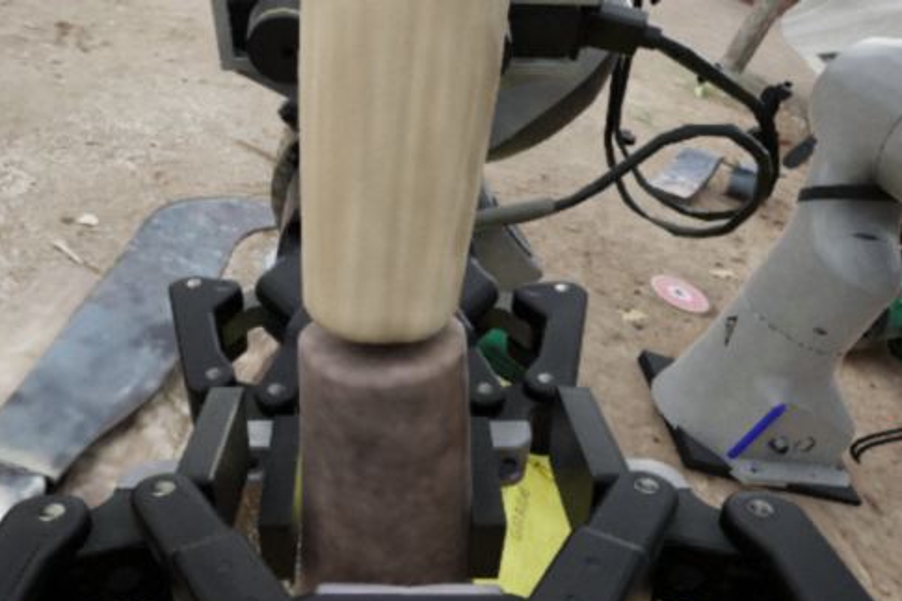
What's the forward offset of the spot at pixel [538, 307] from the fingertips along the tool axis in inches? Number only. 2.3
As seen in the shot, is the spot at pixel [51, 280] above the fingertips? Yes.
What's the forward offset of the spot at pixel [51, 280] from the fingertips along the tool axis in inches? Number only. 11.1
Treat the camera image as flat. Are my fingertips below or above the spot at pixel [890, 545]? Above.
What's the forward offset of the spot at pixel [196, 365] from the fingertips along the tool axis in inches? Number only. 1.0
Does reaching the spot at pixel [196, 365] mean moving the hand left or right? left
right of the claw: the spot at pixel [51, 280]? No.
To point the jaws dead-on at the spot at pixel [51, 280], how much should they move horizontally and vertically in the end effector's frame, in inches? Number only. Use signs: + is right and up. [-8.3, -3.0]
